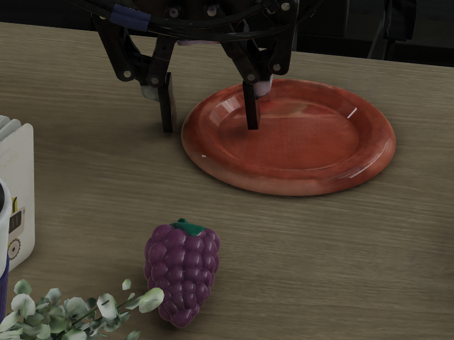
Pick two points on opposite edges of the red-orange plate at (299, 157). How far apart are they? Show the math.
Real size: about 14.7 cm
Edge pixels: (181, 137), (395, 137)
Size in pixels = 395 - 181 = 214 px
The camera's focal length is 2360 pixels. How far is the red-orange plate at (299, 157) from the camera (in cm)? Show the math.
Depth = focal length * real size / size in pixels = 2360 * 14.7 / 214 = 162.1 cm
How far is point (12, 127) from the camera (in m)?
1.454
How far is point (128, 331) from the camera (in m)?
1.445
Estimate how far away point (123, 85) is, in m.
1.685
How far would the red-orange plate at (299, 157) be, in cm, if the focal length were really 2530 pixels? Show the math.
Depth = focal length * real size / size in pixels = 2530 * 14.7 / 214 = 173.8 cm
